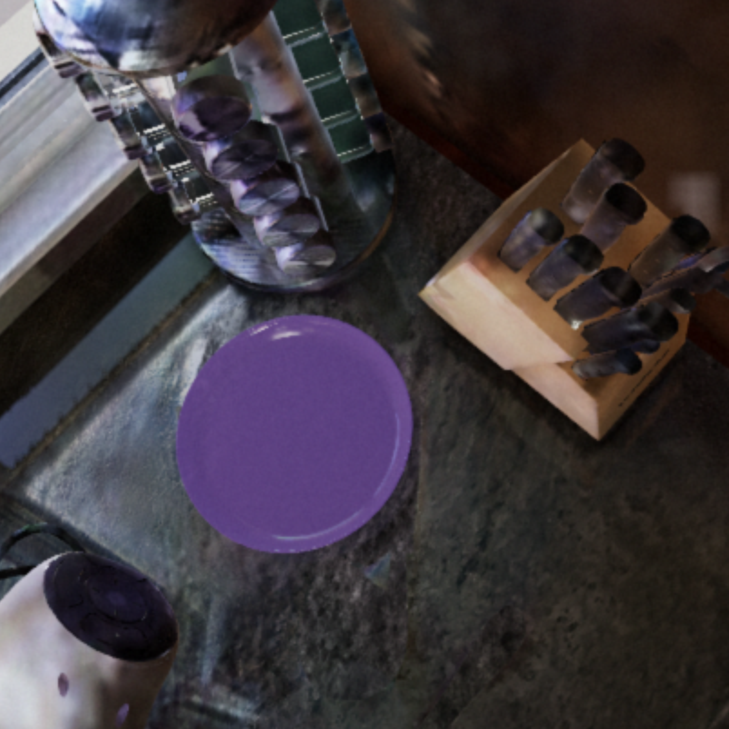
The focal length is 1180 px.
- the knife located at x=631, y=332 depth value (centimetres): 63.0
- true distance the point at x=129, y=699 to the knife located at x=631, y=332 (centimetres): 30.9
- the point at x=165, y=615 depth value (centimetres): 57.3
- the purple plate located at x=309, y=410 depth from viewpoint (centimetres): 93.7
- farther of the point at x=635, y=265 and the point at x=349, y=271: point at x=349, y=271
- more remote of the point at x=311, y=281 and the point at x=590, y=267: point at x=311, y=281
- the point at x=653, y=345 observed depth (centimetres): 67.3
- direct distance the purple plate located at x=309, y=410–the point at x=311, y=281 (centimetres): 10.4
